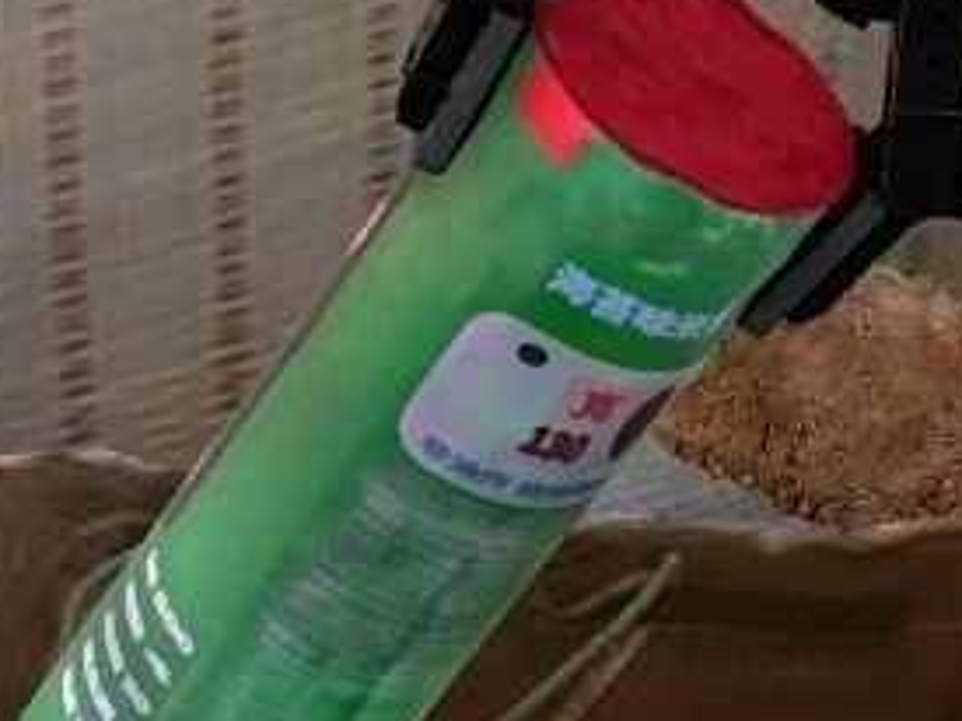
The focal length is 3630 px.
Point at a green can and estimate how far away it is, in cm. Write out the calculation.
Position in the image: (432, 530)
Edge pixels: (291, 329), (559, 542)
Size in the image = sqrt((559 - 291)^2 + (542 - 329)^2) = 342 px
True size: about 6.2 cm
Distance from the camera = focal length * true size / size in the image = 3630 * 6.2 / 342 = 65.8 cm
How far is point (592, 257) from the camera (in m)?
0.61
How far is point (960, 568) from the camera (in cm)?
80.1
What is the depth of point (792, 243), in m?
0.62
